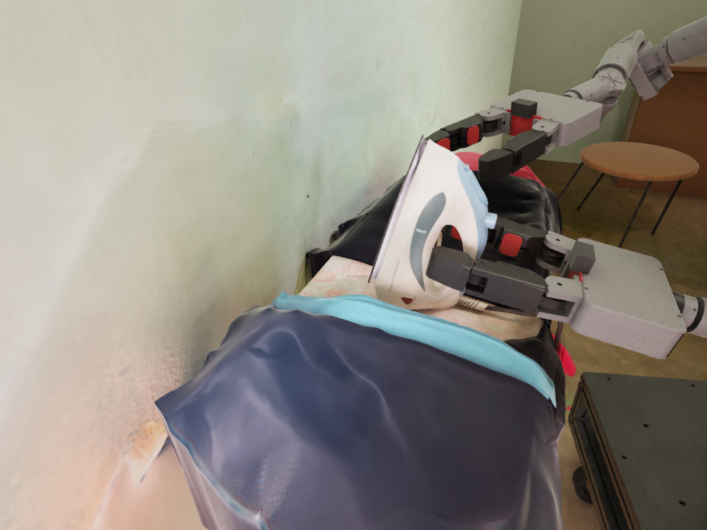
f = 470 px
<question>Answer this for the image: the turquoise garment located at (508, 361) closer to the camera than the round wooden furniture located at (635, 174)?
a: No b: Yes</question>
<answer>b</answer>
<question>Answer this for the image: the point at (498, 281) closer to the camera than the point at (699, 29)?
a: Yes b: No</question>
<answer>a</answer>
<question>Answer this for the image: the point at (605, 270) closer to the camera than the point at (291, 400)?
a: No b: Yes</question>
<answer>a</answer>
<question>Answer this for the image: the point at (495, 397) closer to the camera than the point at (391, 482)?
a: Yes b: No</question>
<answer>b</answer>
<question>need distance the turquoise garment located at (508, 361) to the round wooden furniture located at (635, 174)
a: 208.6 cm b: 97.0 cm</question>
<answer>a</answer>
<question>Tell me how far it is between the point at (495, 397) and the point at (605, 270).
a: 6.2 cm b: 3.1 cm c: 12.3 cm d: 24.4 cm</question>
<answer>d</answer>
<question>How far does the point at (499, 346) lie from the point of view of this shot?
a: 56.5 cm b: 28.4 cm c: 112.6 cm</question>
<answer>a</answer>
